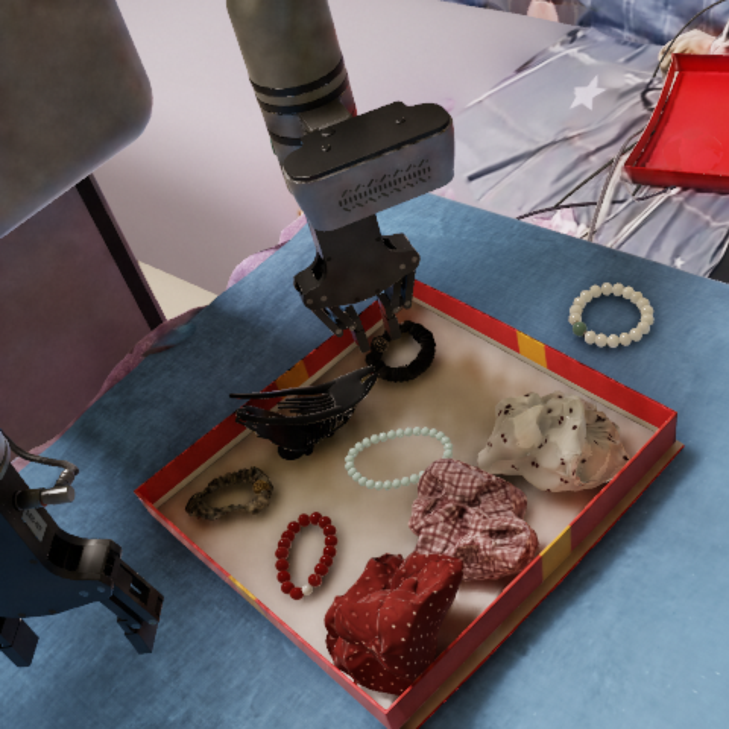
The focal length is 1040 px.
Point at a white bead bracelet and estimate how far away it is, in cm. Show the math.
Location: (600, 339)
Edge pixels: (569, 310), (654, 320)
Size in pixels = √((654 − 569)² + (320 − 310)²) = 86 px
True size ≈ 6.6 cm
Distance from the camera = focal length × true size ÷ size in pixels = 1040 × 6.6 ÷ 86 = 79.8 cm
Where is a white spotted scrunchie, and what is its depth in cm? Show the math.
Location: (564, 450)
Edge pixels: (543, 490), (574, 395)
Size in pixels = √((574 − 543)² + (490 − 395)²) = 100 px
True size ≈ 6.6 cm
Distance from the camera = focal length × true size ÷ size in pixels = 1040 × 6.6 ÷ 100 = 68.6 cm
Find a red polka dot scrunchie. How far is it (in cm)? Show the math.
Location: (374, 644)
Edge pixels: (361, 686), (409, 554)
Size in pixels = √((409 − 361)² + (686 − 554)²) = 140 px
True size ≈ 8.1 cm
Distance from the camera = focal length × true size ÷ size in pixels = 1040 × 8.1 ÷ 140 = 60.2 cm
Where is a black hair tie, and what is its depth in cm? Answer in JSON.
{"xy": [374, 357], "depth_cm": 80.5}
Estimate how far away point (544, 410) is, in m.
0.672
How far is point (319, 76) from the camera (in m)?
0.603
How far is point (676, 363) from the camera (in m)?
0.765
